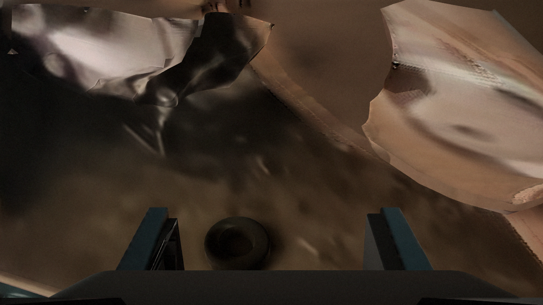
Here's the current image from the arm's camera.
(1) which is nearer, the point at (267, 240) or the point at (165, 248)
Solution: The point at (165, 248), I think.
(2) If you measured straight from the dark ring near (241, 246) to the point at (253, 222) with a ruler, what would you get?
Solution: It's about 1.2 centimeters.
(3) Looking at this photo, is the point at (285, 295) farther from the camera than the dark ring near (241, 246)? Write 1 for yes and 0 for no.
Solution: 0
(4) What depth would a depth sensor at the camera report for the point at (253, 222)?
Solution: Depth: 25.7 centimeters.
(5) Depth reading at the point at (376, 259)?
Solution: The point at (376, 259) sits about 10.8 centimeters away.
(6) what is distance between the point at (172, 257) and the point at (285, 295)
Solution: Around 8.3 centimeters, point to point.
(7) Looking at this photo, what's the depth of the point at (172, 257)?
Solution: The point at (172, 257) sits about 10.6 centimeters away.
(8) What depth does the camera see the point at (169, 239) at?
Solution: The depth is 10.9 centimeters.
